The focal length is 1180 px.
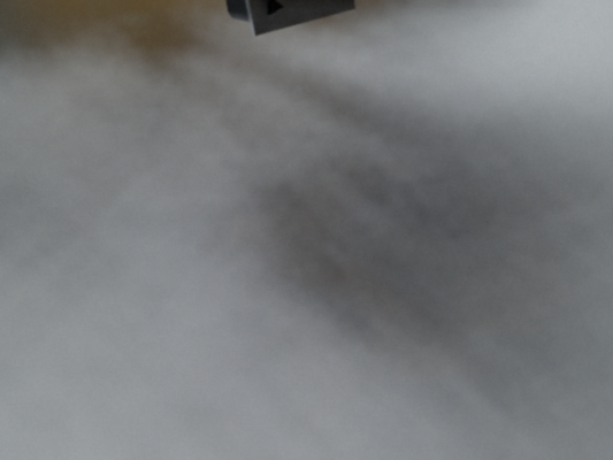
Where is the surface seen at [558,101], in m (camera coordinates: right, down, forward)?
(0.076, -0.039, 0.359)

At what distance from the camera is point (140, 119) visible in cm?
34.6

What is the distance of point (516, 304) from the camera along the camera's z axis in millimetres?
296

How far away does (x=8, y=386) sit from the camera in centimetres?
27.1

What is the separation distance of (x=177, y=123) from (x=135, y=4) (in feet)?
0.217

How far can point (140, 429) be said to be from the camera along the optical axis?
264mm

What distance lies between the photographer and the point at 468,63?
1.221ft

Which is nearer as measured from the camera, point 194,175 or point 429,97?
point 194,175

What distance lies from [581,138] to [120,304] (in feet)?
0.474

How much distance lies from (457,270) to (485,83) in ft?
0.275

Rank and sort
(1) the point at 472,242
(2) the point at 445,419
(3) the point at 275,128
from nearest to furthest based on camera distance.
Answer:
(2) the point at 445,419, (1) the point at 472,242, (3) the point at 275,128

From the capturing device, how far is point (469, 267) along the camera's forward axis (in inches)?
12.03

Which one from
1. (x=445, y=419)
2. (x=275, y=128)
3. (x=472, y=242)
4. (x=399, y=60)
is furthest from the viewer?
(x=399, y=60)

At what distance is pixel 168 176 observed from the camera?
32.7 centimetres

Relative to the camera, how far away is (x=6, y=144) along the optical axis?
1.100 feet

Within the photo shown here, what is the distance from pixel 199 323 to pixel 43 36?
135 mm

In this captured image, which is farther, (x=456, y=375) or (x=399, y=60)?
(x=399, y=60)

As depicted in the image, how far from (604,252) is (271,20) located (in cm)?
10.8

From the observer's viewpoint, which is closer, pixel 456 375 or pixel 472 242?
pixel 456 375

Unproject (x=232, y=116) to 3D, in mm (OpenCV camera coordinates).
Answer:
(-22, -33, 348)

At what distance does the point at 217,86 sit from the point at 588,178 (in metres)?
0.113

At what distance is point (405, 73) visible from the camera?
14.46 inches

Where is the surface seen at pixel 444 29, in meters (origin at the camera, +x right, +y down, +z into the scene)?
(0.045, -0.065, 0.386)
